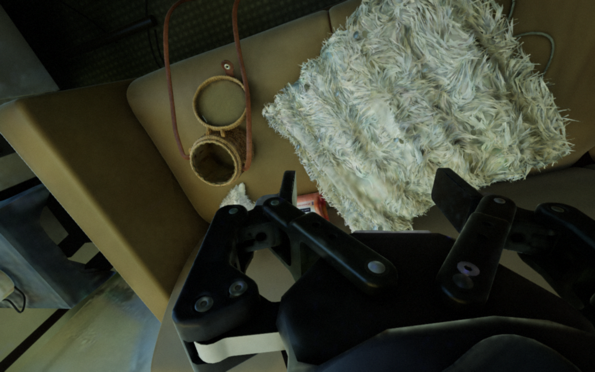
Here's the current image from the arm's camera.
**Question:** Please tell me if, in the camera image, the end effector must shift up or down to be aimed at the cream shaggy pillow @ (404, 68).
**Answer:** Up.

**Question:** You're trying to reach the cream shaggy pillow @ (404, 68). Move left or right?
**Answer:** Right.

**Question:** For point (401, 99), what's the left/right correction for the gripper in centimetres?
**Answer:** Right: 12.0cm.

